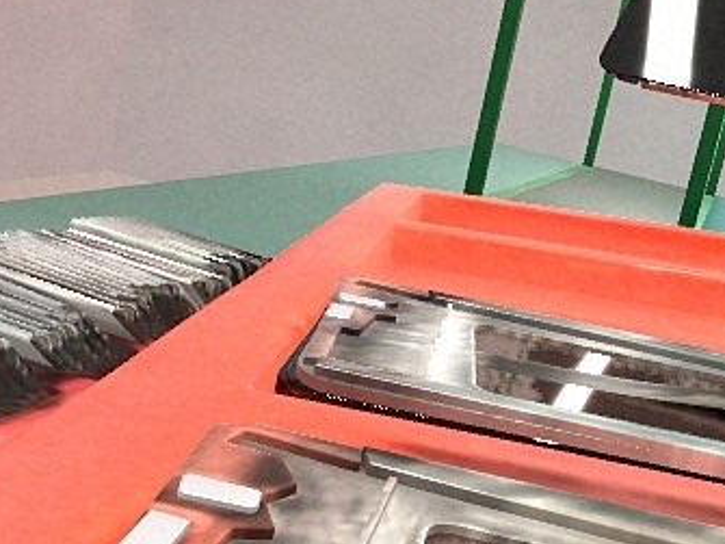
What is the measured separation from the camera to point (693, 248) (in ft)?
1.450

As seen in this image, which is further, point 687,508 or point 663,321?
point 663,321

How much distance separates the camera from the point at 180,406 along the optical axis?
6.06 inches

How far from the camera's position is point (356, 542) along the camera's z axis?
0.391ft

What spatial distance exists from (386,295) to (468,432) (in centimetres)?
6.3

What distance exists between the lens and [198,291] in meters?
0.867

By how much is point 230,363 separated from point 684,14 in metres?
0.333

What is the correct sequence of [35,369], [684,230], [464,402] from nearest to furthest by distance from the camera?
[464,402] → [684,230] → [35,369]

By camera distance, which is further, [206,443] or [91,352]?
[91,352]

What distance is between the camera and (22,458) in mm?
129

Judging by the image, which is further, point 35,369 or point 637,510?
point 35,369

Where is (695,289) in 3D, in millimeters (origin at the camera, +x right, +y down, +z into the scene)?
(112, 6, 341)

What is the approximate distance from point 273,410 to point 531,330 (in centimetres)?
8.5

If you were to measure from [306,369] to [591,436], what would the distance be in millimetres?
48

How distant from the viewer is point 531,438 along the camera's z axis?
0.550ft

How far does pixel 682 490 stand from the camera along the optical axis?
0.500ft

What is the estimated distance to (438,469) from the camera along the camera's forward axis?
13.9 centimetres

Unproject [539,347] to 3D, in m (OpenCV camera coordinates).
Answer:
(0.038, 0.016, 0.219)

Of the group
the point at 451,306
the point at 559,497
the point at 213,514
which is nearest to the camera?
the point at 213,514

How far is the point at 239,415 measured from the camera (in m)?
0.154

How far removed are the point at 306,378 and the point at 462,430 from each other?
0.089 feet

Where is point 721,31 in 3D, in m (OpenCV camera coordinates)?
(0.153, -0.102, 0.429)

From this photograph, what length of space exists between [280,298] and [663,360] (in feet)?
0.278
